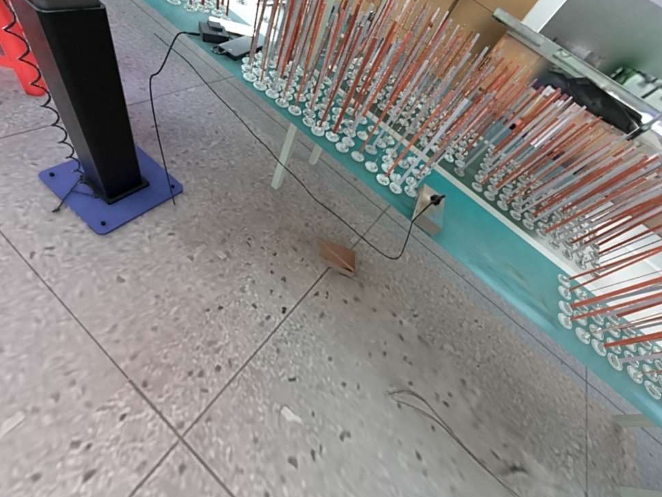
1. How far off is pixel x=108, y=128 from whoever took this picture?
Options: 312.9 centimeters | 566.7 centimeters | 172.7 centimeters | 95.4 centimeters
95.4 centimeters
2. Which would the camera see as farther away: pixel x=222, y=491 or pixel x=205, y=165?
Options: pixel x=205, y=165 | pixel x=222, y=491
pixel x=205, y=165
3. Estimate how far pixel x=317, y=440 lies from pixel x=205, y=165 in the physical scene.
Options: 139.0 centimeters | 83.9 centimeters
139.0 centimeters
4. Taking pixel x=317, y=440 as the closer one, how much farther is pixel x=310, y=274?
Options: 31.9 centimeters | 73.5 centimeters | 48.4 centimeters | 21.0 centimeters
31.9 centimeters
